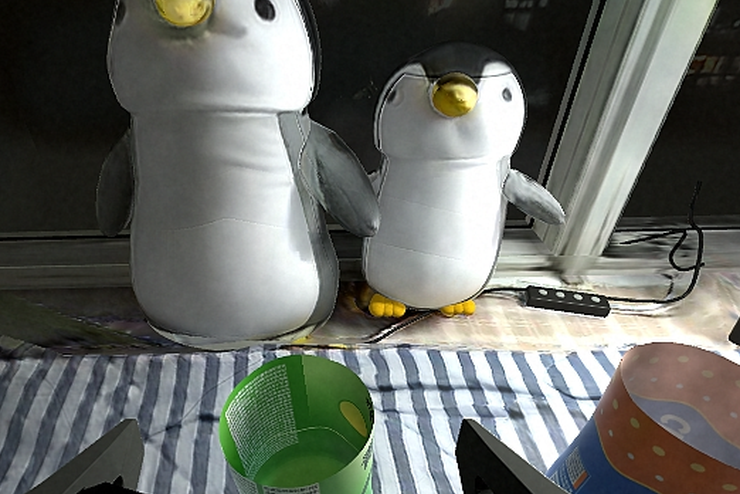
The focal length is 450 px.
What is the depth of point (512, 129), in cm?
32.2
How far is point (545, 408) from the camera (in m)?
0.316
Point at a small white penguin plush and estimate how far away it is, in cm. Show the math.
Location: (425, 186)
Opposite edges: (462, 40), (462, 313)
Apparent size = 313 - 40 = 273 px
Real size: about 22.4 cm
Distance from the camera = focal length * real size / apparent size = 450 * 22.4 / 273 = 36.9 cm
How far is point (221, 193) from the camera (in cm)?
31.1
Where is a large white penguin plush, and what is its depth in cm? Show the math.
Location: (264, 267)
Opposite edges: (108, 151), (352, 151)
Apparent size = 352 - 108 = 244 px
Real size: about 18.0 cm
Distance from the camera = focal length * real size / apparent size = 450 * 18.0 / 244 = 33.2 cm
